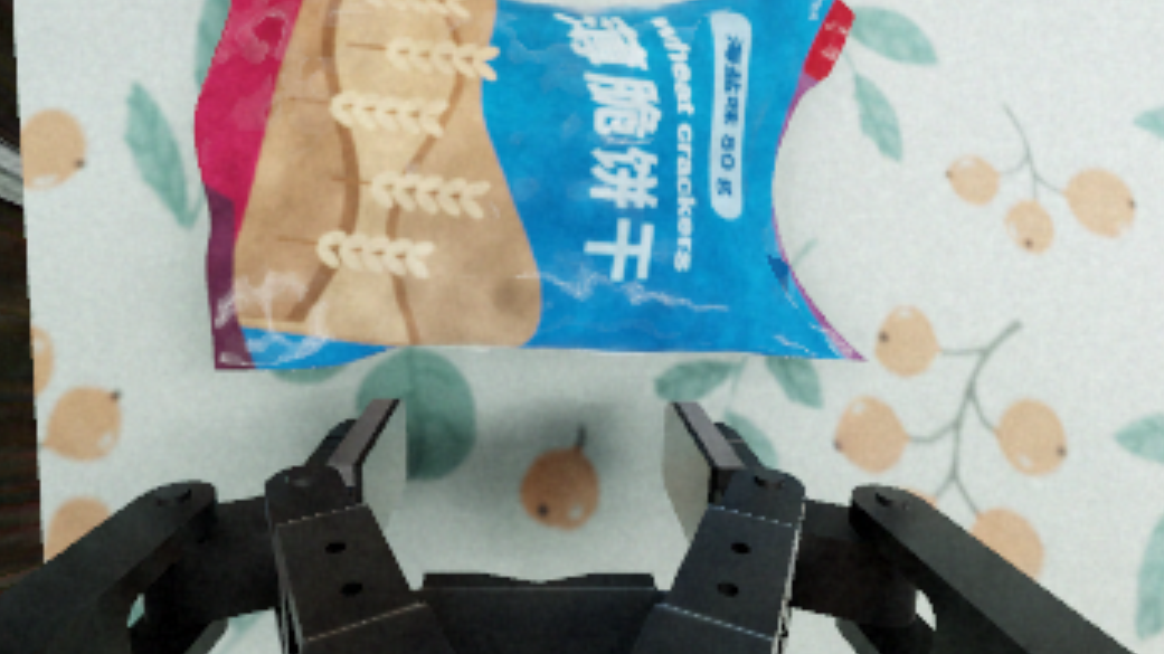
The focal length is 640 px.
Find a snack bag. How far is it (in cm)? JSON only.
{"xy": [595, 125], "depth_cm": 15.4}
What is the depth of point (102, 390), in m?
0.172
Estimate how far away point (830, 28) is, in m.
0.189
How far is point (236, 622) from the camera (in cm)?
16.2
